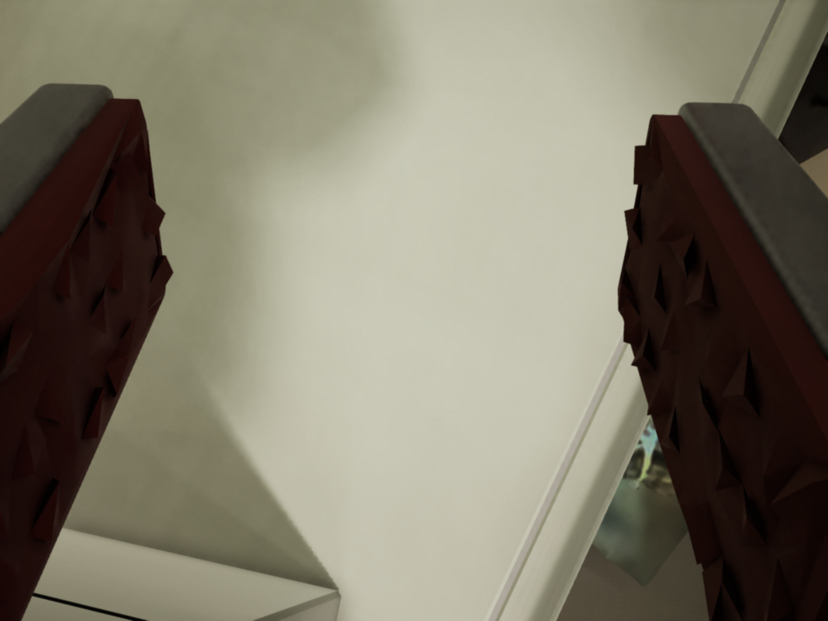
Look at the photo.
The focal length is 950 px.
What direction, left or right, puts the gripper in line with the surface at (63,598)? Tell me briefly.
left
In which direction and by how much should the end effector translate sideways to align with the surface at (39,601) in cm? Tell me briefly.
For the surface at (39,601): 6.5 cm left.
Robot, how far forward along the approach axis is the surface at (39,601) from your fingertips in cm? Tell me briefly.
Approx. 4.4 cm.
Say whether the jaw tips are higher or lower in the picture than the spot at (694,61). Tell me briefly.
The jaw tips are lower in the picture.
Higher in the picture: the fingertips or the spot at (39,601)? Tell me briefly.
In the picture, the fingertips appear higher than the spot at (39,601).
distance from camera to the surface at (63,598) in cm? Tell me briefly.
Depth: 17.3 cm.
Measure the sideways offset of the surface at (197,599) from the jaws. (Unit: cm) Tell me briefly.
From here, 4.5 cm left.
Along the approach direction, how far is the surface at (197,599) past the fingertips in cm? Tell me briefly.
About 6.7 cm, forward only.
